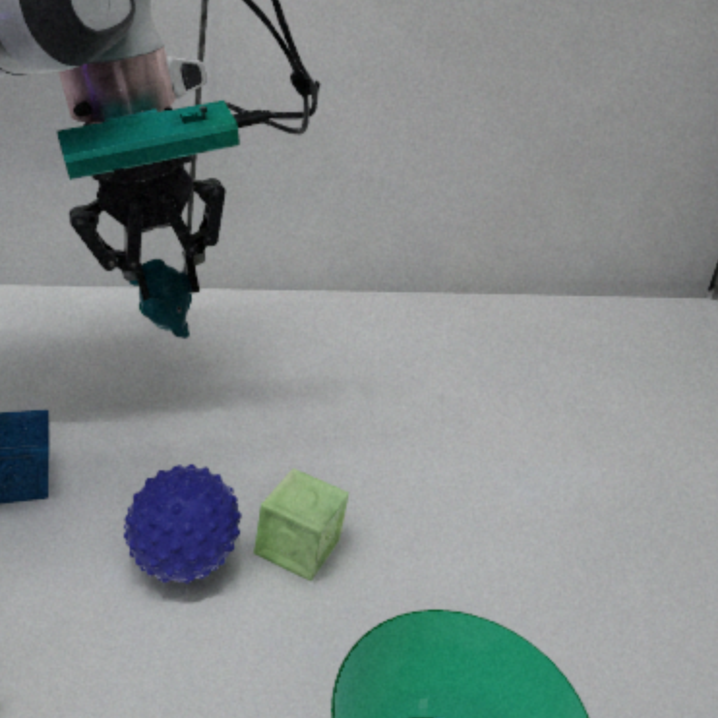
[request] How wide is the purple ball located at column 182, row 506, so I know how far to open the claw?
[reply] 80 millimetres
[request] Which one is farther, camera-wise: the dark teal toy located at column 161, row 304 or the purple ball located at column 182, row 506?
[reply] The dark teal toy
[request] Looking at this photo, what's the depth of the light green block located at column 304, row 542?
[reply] 597 millimetres
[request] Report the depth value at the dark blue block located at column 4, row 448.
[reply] 608 millimetres
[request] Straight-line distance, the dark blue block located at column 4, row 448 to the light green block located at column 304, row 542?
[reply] 250 millimetres
